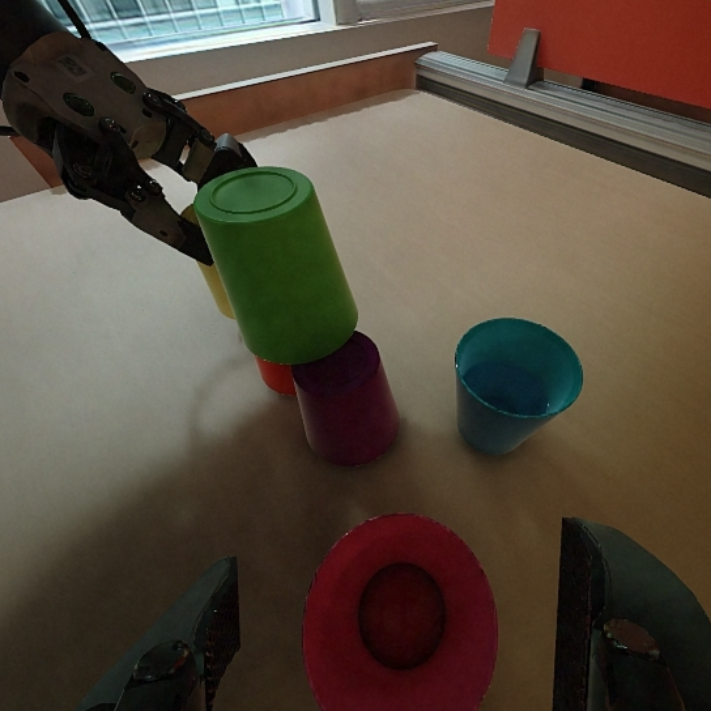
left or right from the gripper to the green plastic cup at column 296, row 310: left
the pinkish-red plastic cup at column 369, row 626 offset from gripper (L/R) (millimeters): left by 19
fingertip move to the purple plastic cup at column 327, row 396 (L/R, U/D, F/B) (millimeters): left by 41, up by 45, forward by 73
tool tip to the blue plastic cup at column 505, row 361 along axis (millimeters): 136
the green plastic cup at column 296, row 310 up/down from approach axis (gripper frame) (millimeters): up by 92
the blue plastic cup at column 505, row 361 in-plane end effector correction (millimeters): right by 76, up by 62
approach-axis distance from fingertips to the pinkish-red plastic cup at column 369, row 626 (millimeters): 63
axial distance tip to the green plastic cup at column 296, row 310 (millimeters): 63
